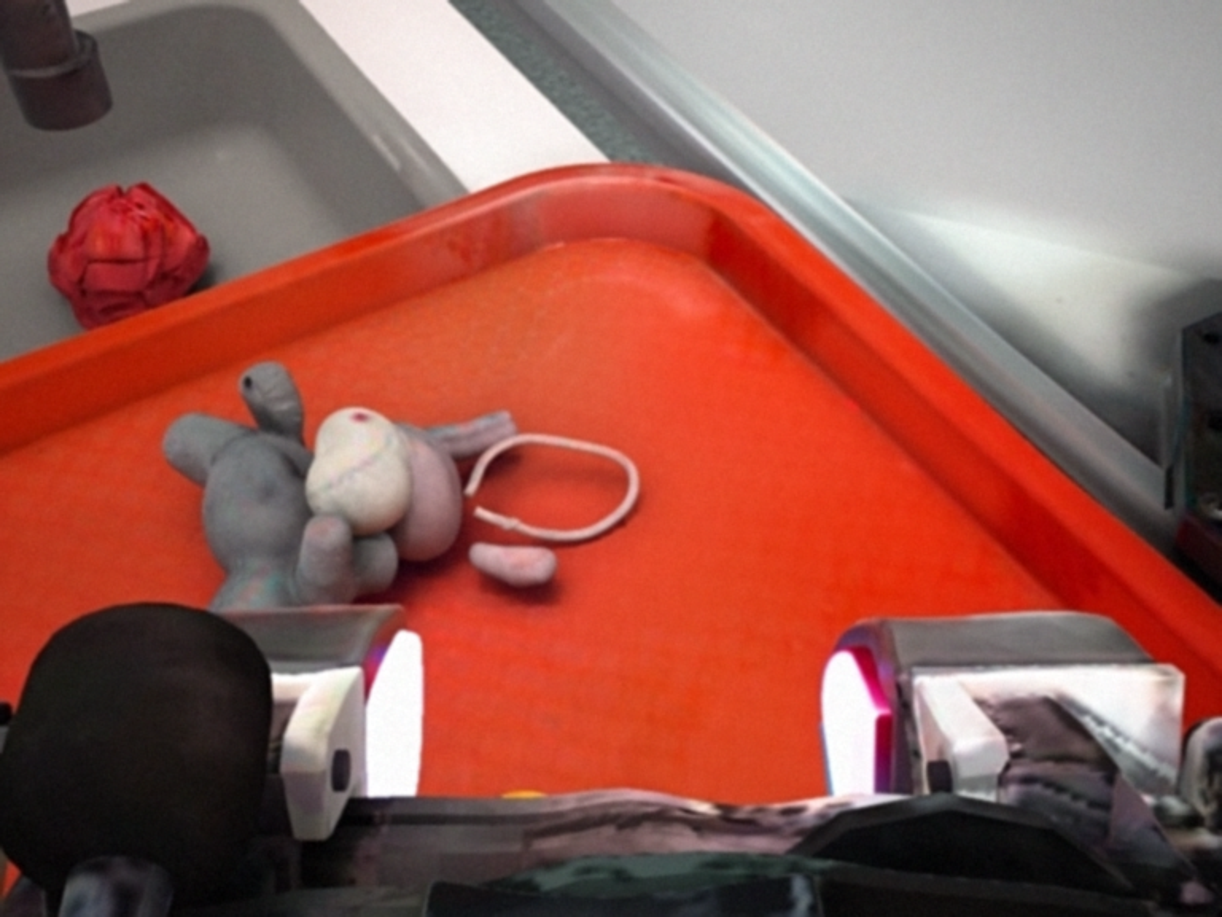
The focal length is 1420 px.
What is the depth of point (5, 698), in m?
0.302
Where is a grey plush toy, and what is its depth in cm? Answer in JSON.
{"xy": [385, 479], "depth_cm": 29.1}
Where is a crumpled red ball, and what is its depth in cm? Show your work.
Pixel: (126, 276)
Endpoints: (70, 305), (176, 209)
Apparent span = sqrt((176 - 70)^2 + (305 - 209)^2) = 143 px
Actual span: about 4.8 cm
Distance from the camera = focal length * actual span / apparent span = 1420 * 4.8 / 143 = 47.7 cm
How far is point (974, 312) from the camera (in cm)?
37.1
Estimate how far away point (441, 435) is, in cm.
32.4
